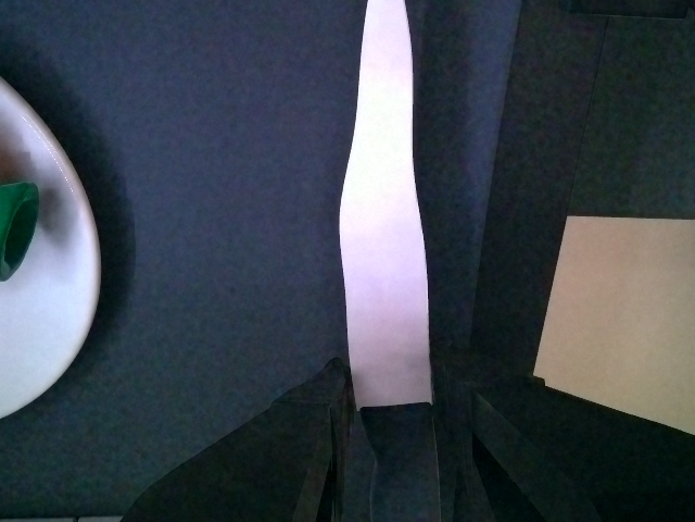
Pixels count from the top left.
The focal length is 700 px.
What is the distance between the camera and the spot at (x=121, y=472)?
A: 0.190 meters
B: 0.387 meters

A

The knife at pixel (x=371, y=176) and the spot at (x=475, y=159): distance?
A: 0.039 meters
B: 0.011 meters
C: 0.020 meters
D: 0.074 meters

A

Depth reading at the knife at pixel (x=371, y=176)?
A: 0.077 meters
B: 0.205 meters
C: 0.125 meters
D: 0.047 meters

C

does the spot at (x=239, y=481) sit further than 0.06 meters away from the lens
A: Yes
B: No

A

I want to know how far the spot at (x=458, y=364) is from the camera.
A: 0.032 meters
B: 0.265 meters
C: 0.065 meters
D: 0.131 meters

D

